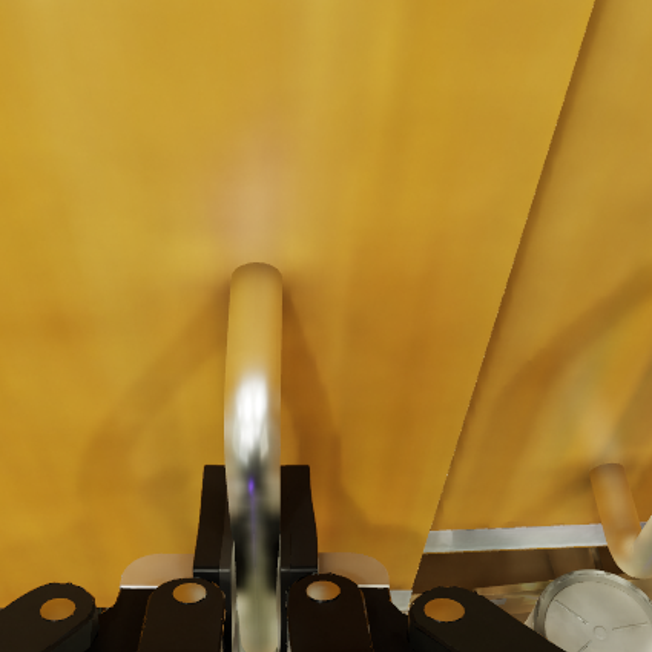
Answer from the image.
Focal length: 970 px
Depth-wise, how much farther is pixel (45,310) than pixel (477,65), in centimeters? -> ~3.6 cm
Tell which is farther away: pixel (582,629) or pixel (46,273). -> pixel (582,629)
Distance of pixel (281,275) from the lens, in centimeters? -> ~16.1 cm
